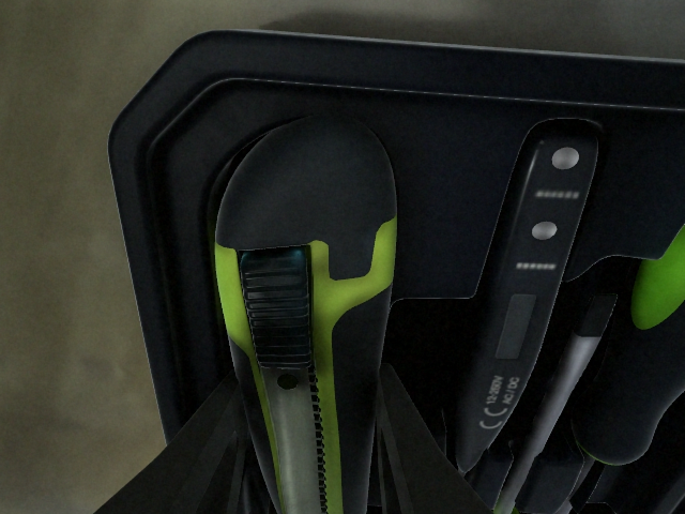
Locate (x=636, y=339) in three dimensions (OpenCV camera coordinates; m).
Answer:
(0.071, 0.020, 0.103)

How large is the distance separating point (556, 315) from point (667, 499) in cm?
6.5

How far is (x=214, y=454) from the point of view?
0.084 meters

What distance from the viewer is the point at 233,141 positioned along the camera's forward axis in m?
0.077

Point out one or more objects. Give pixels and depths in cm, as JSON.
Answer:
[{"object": "green handled screwdriver", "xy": [596, 323], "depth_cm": 10.0}]

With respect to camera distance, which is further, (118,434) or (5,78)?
(118,434)

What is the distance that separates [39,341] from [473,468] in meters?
0.145

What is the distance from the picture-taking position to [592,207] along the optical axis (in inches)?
3.27

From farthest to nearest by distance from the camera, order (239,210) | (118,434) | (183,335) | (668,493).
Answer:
(118,434) → (668,493) → (183,335) → (239,210)

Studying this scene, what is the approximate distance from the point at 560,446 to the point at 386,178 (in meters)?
0.105

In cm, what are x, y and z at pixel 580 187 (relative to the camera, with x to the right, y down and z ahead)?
(4.5, -1.3, 8.1)

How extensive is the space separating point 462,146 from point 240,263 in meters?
0.047

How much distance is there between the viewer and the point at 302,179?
73 millimetres

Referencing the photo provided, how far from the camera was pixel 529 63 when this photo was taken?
0.214 feet

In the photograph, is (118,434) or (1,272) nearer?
(1,272)

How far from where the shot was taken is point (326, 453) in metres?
0.112

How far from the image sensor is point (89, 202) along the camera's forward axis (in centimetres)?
11.5

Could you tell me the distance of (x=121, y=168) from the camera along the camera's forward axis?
0.074m
